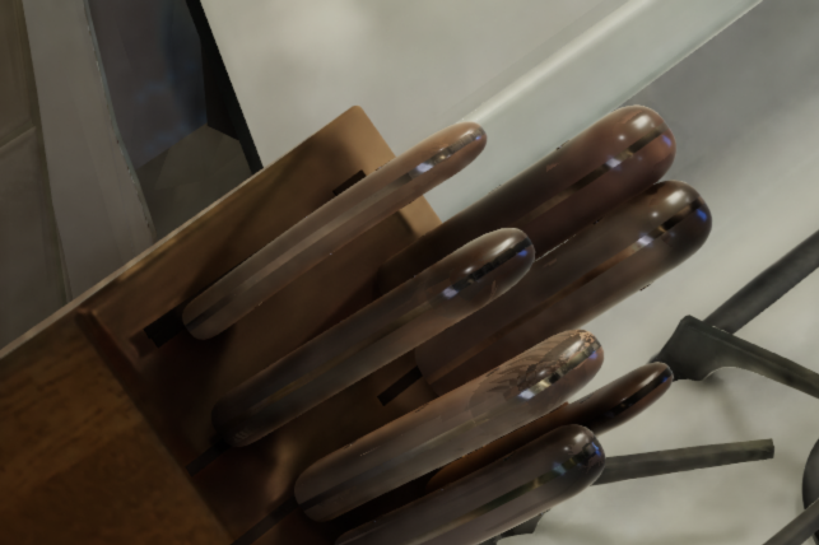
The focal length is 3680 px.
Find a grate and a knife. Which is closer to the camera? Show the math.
Grate: pixel (698, 352), depth ≈ 133.4 cm
Knife: pixel (541, 467), depth ≈ 92.7 cm
Comparison: 92.7 < 133.4
Closer: knife
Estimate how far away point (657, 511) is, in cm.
130.2
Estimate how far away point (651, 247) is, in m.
0.951
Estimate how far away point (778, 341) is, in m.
1.357
